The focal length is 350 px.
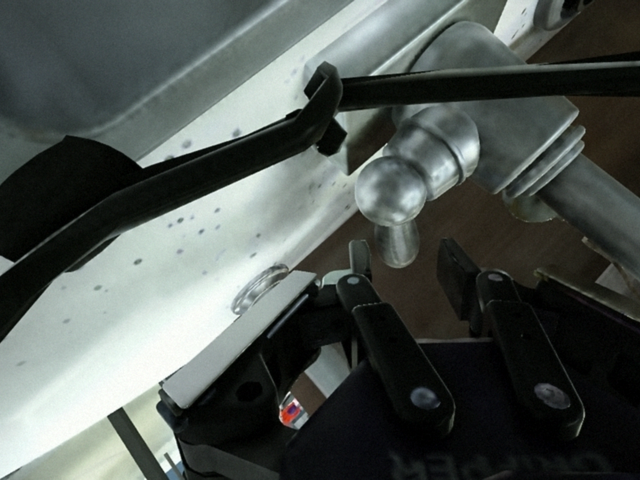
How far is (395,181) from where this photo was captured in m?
0.11

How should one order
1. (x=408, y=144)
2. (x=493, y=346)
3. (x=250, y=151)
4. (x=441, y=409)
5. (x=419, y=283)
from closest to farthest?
(x=250, y=151)
(x=441, y=409)
(x=493, y=346)
(x=408, y=144)
(x=419, y=283)

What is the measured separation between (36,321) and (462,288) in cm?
14.3

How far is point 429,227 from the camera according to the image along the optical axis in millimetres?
253

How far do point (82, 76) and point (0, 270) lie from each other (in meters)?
0.05

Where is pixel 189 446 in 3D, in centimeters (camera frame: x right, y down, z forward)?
(-2.8, 4.4, 7.6)

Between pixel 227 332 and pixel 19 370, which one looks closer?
pixel 227 332

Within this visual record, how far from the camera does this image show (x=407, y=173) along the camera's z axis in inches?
4.40

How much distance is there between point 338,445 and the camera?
0.221ft

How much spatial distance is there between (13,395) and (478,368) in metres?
0.16

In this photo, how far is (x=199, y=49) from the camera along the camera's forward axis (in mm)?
81

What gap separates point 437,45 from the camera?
111 mm

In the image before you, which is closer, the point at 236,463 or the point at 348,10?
the point at 236,463

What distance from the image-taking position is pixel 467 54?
0.354ft

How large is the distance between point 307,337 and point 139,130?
0.08 meters

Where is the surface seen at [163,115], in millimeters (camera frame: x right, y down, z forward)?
(-37, -30, 85)

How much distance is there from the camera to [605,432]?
65 millimetres
